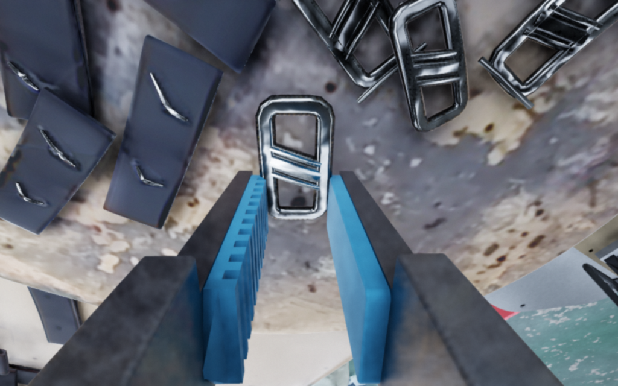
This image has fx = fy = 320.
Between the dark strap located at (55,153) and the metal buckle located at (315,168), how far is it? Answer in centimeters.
8

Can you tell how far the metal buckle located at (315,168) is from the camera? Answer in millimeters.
79

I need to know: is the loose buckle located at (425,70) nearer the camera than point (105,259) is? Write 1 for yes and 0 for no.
1

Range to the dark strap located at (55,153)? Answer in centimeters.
9

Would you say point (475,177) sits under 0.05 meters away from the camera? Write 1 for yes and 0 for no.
0

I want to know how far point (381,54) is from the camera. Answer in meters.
0.09

